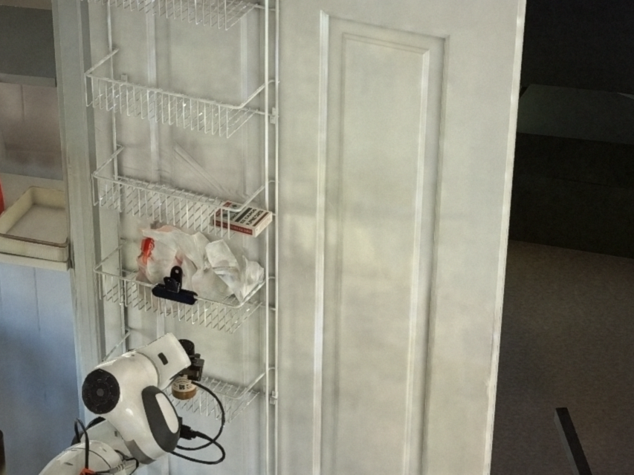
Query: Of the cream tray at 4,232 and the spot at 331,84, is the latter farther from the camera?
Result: No.
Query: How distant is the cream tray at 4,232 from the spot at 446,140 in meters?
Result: 1.03m.
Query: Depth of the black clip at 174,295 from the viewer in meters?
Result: 3.29m.
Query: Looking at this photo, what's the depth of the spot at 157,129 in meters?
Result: 3.30m.
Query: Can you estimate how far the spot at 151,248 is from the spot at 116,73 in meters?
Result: 0.31m.
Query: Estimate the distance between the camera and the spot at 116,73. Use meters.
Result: 3.27m.
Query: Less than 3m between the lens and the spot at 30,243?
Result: No.
